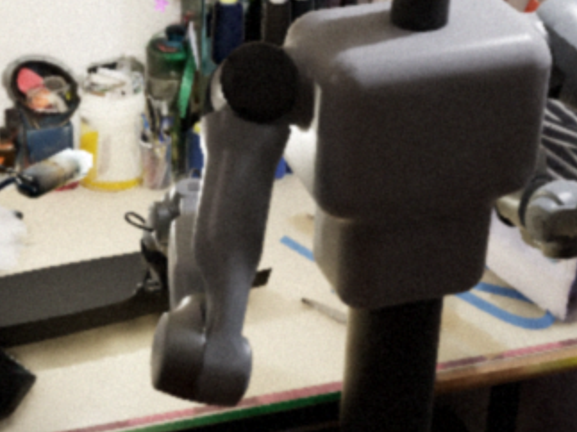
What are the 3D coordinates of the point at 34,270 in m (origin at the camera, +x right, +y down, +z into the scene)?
(-0.412, 0.088, 2.944)

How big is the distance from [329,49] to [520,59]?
23.4 centimetres

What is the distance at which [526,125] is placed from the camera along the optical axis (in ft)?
7.545

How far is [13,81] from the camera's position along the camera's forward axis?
120.88 inches

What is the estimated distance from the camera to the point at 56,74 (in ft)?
10.240

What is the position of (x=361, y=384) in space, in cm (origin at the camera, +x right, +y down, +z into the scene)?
(10.1, 23.3, 252.0)

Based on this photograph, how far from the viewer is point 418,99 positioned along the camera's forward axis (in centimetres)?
222.3

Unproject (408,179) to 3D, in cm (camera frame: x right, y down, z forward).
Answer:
(14.8, -4.5, 228.0)

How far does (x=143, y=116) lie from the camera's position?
3.104m

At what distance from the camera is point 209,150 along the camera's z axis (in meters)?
2.224

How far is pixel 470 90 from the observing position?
2.243 meters

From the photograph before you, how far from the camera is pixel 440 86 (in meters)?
2.225

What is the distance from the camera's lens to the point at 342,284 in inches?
94.18
